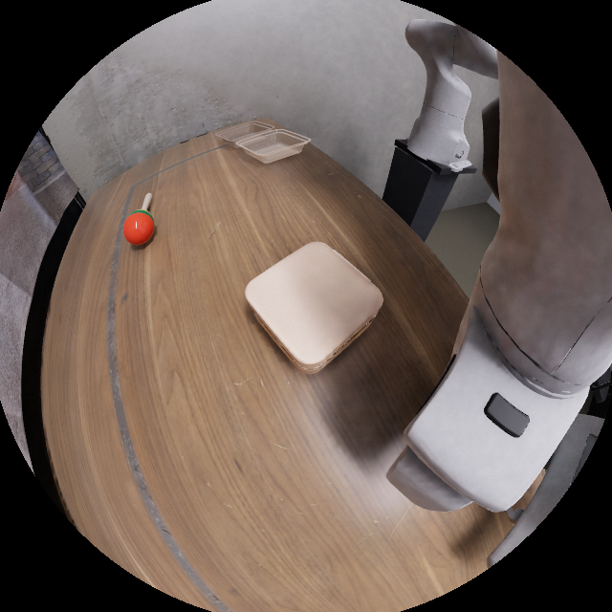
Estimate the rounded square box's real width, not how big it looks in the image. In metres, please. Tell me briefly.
0.100 m, roughly.

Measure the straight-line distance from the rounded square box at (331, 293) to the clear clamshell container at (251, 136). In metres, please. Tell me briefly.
approx 0.491 m

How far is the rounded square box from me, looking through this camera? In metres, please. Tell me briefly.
0.188 m.

